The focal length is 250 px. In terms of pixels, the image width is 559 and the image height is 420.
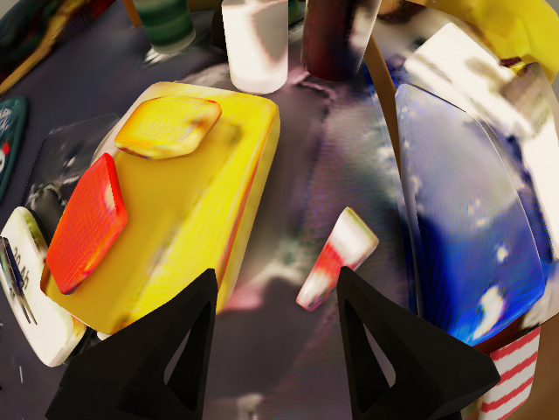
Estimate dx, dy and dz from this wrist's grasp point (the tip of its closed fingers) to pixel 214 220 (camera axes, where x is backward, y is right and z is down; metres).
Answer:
(-0.032, -0.036, -0.025)

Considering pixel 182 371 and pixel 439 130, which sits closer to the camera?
pixel 182 371

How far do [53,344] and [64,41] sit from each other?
0.490 meters

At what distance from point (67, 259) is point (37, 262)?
0.256 ft

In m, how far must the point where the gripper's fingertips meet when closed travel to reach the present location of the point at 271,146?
0.092

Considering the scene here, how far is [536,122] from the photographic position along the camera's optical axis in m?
0.242

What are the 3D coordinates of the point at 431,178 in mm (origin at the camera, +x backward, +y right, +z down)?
(-207, 143, -29)

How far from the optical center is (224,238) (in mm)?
140

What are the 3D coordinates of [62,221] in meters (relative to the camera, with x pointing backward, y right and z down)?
(-0.128, -0.148, 0.008)

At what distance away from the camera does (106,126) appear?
0.674 ft

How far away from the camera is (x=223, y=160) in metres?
0.155

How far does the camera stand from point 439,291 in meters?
0.179

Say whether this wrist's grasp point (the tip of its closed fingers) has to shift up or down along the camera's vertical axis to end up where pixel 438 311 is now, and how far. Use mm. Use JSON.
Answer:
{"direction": "down", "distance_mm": 56}

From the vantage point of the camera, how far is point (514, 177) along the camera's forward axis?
22.9 cm

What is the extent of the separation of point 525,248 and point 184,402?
33.3cm

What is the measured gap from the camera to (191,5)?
0.258 meters

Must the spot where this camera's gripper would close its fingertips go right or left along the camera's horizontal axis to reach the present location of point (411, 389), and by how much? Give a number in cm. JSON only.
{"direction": "right", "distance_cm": 3.2}

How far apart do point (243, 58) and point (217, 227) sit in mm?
135

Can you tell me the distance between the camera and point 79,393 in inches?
1.22

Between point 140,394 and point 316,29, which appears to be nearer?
point 140,394

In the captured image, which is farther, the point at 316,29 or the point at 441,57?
the point at 441,57

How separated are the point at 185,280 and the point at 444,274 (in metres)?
0.202

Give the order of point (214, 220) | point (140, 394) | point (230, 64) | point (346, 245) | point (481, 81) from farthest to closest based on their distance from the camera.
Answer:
point (481, 81) > point (230, 64) > point (346, 245) > point (214, 220) > point (140, 394)

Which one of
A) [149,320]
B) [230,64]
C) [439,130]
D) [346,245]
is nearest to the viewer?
[149,320]

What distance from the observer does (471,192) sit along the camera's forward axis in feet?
0.667

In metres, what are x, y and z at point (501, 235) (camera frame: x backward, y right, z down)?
(-0.189, 0.228, 0.026)

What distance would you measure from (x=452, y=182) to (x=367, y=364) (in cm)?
20.1
